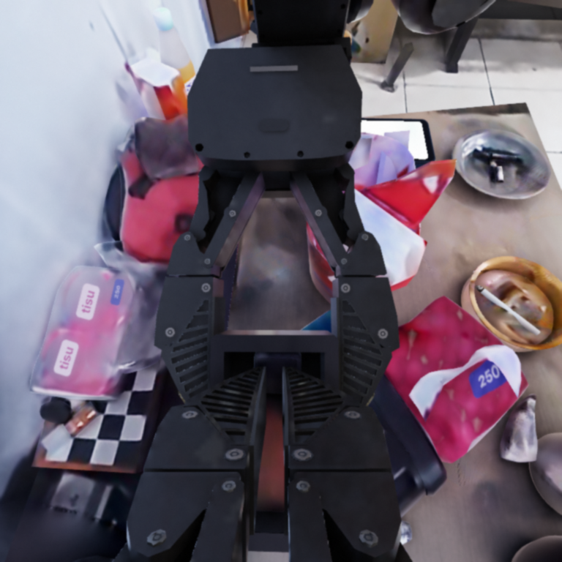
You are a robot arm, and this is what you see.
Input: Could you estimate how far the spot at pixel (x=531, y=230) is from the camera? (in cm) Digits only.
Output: 37.5
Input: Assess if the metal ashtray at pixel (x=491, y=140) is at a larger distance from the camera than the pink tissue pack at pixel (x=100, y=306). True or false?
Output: False.
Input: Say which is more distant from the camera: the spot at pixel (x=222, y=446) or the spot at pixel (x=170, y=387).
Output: spot at pixel (x=170, y=387)
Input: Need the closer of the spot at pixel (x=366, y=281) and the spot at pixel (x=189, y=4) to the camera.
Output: spot at pixel (x=366, y=281)
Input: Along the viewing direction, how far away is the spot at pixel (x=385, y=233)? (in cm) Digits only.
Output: 24.7
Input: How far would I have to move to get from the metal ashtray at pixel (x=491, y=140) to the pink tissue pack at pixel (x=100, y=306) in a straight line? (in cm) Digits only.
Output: 61.3
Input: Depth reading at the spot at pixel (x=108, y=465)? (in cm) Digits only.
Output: 47.5
